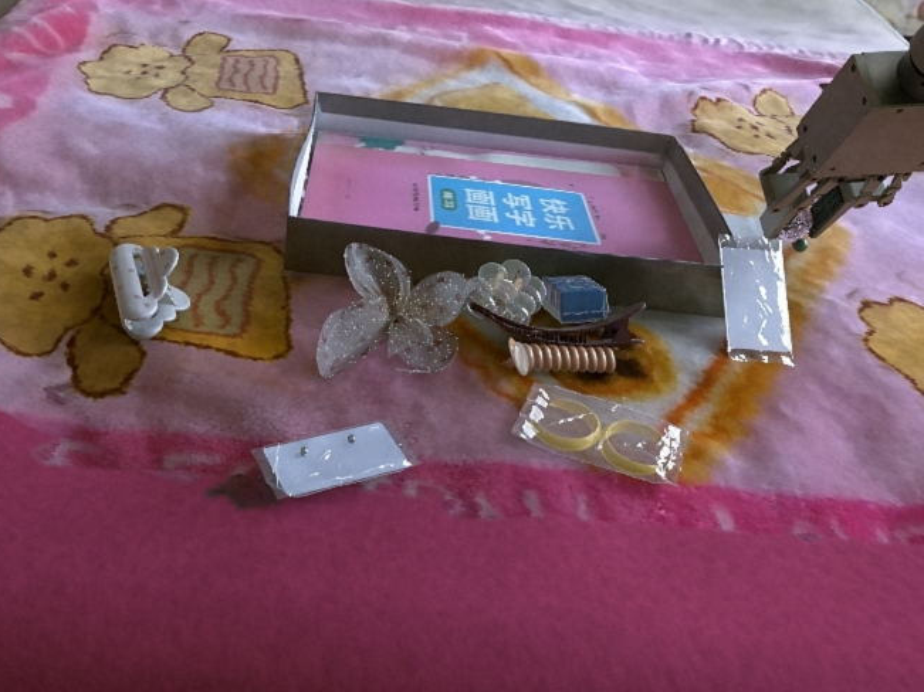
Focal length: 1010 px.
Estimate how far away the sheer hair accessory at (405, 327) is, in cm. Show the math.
True span: about 7.5 cm
Edge pixels: (340, 309), (458, 343)
Span in the image = sqrt((458 - 340)^2 + (343 - 309)^2) = 123 px
Distance from the camera = focal length * true span / span in the image = 1010 * 7.5 / 123 = 61.6 cm
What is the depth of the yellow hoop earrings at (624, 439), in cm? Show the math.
True span: about 9.2 cm
Edge pixels: (521, 409), (682, 457)
Span in the image = sqrt((682 - 521)^2 + (457 - 409)^2) = 168 px
Distance from the camera = focal length * true span / span in the image = 1010 * 9.2 / 168 = 55.3 cm
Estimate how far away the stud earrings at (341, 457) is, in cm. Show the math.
True span: about 7.8 cm
Edge pixels: (264, 475), (407, 442)
Span in the image = sqrt((407 - 264)^2 + (475 - 442)^2) = 147 px
Distance from the camera = focal length * true span / span in the image = 1010 * 7.8 / 147 = 53.6 cm
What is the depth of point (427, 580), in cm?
47.3
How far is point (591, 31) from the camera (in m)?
1.224
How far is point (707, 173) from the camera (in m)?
0.911
